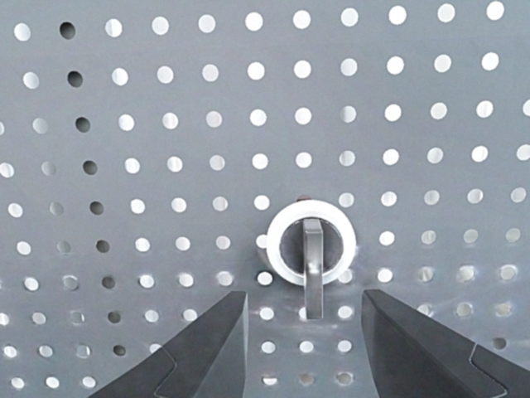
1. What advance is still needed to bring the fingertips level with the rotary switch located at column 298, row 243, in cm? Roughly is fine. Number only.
5
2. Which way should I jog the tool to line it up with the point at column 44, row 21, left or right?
left
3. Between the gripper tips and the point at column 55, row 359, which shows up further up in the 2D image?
the gripper tips
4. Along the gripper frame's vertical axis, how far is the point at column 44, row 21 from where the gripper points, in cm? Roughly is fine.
up 8
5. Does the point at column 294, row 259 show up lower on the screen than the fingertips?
no
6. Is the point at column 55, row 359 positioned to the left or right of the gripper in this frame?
left
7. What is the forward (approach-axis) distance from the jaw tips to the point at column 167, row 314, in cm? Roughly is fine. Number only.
6
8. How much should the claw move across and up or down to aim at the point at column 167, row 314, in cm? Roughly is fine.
left 5, down 4
